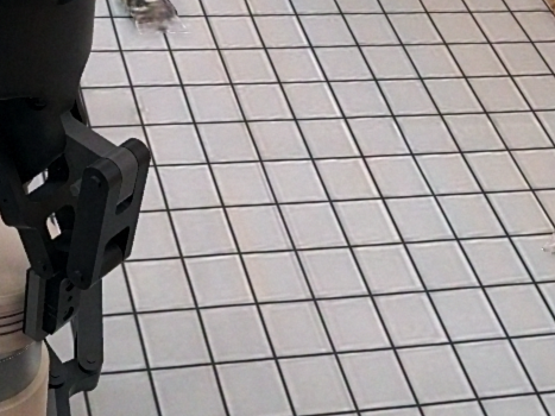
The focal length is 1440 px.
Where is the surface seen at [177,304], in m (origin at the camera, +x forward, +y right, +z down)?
(0.886, -0.061, 0.059)

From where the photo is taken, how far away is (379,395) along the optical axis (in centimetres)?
84.9

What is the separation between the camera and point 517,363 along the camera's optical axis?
88.6cm

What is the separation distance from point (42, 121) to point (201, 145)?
504 millimetres

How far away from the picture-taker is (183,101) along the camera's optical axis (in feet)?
3.458

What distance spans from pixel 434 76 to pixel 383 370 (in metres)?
0.335

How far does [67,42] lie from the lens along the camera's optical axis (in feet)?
1.637

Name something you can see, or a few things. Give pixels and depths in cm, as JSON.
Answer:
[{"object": "dark wrapped candy", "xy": [146, 2], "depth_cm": 113.8}]

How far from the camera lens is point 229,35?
1.133 meters

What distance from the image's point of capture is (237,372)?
848mm

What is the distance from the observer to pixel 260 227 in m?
0.954

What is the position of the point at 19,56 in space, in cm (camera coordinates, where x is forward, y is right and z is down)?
(48.8, -8.8, -5.1)

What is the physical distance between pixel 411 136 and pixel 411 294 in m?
0.175

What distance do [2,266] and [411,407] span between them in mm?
339

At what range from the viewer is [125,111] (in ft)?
3.396
